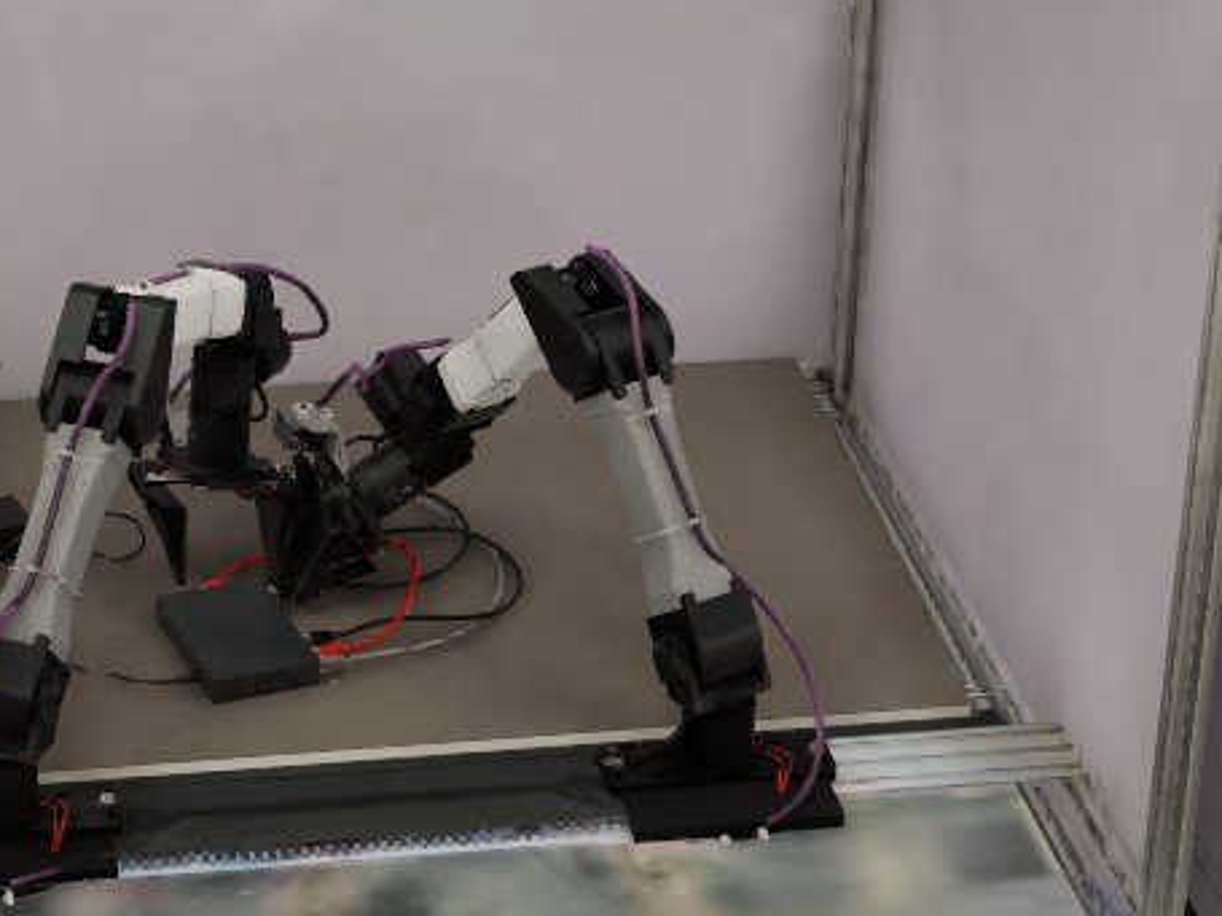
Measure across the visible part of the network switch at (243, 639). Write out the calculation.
Physical size ~ 10.9 cm
Endpoints: (177, 652), (297, 629)
Apparent size = sqrt((297 - 177)**2 + (652 - 629)**2) = 122 px
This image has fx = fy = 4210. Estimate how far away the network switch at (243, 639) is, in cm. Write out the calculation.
Depth = focal length * physical size / apparent size = 4210 * 10.9 / 122 = 376.1 cm
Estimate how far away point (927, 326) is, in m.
4.074
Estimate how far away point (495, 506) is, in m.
4.033
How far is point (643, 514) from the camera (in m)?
3.562
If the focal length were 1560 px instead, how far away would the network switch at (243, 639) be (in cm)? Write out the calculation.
Depth = focal length * physical size / apparent size = 1560 * 10.9 / 122 = 139.4 cm
